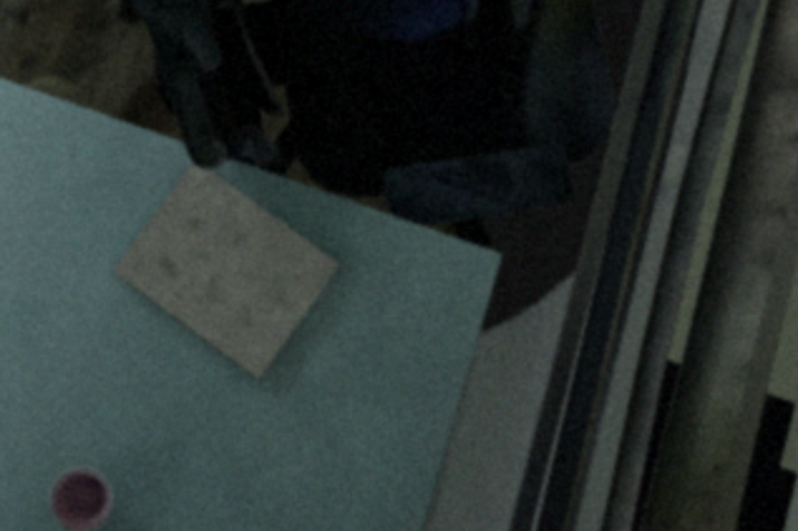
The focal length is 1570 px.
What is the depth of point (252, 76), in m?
1.978
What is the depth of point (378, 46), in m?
2.315
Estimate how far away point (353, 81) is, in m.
2.304
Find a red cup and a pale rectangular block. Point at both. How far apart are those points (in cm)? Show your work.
Red cup: at (91, 499), depth ~ 187.4 cm
Pale rectangular block: at (195, 270), depth ~ 190.1 cm
Offset across the image ~ 29.7 cm
Depth offset = 190.1 - 187.4 = 2.7 cm
Total distance = sqrt(offset across the image**2 + depth offset**2) = sqrt(29.7**2 + 2.7**2) = 29.8 cm
